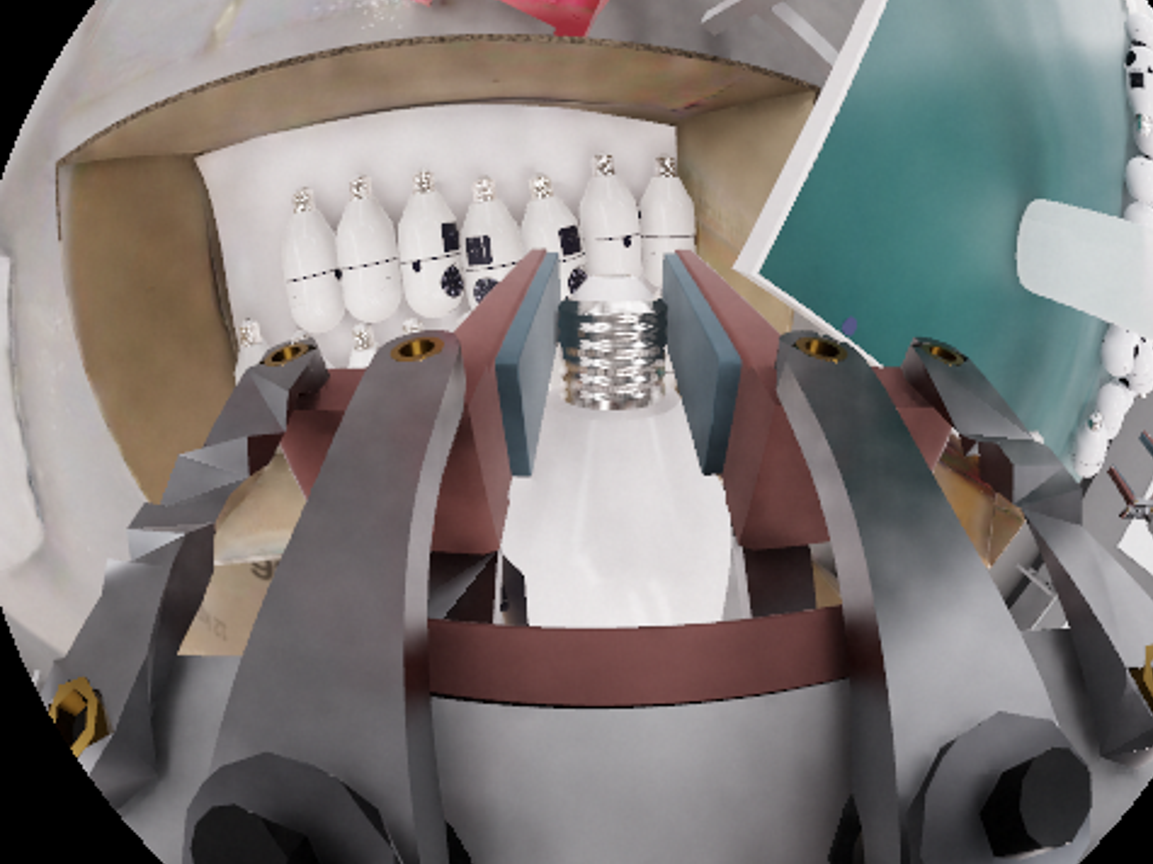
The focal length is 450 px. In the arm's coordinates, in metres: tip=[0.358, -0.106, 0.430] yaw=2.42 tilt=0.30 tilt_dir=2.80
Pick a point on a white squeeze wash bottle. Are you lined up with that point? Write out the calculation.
White squeeze wash bottle: at (1098, 251)
Spot straight below the gripper: (505, 223)
Error right in the image: about 0.310 m
Error up in the image: about 0.041 m, after correcting for the viewing angle (in raw pixels, the point is below the landing spot)
Image right, in the arm's axes = (cos(yaw), sin(yaw)) = (cos(2.42), sin(2.42)) = (-0.751, 0.661)
Image up, in the arm's axes = (-sin(yaw), cos(yaw)) = (-0.661, -0.751)
Move = error right * image right + error up * image up = 0.310 * (-0.751, 0.661) + 0.041 * (-0.661, -0.751) = (-0.260, 0.174) m
Target = tip + move = (0.358, -0.106) + (-0.260, 0.174) = (0.098, 0.068) m
Distance to move = sqrt((-0.260)^2 + 0.174^2) = 0.313 m
Lined up (within 0.02 m)? 0.313 >= 0.02, so no
